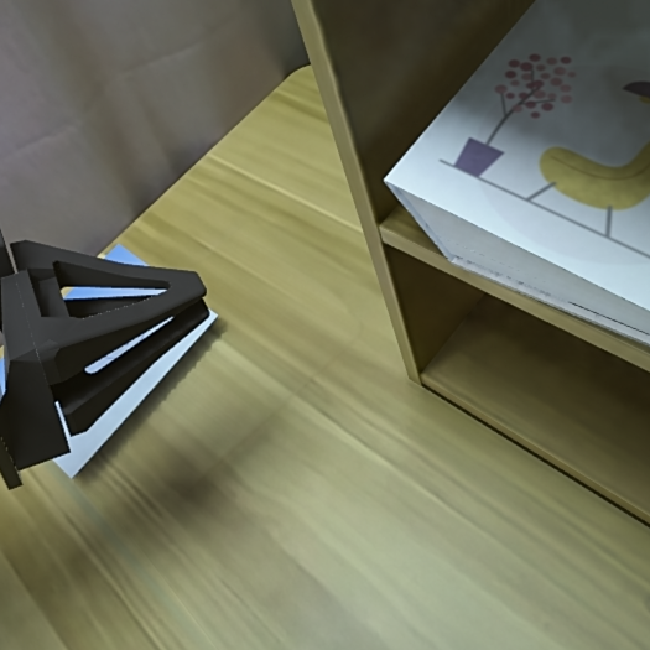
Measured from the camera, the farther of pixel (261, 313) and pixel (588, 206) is pixel (261, 313).
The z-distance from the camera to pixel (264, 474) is four hundred twenty-nine millimetres.
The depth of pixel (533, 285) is two hundred forty-seven millimetres.
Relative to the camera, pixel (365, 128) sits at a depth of two hundred fifty millimetres.
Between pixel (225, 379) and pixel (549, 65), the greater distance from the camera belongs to pixel (225, 379).
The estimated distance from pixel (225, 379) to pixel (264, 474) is eighty-five millimetres.
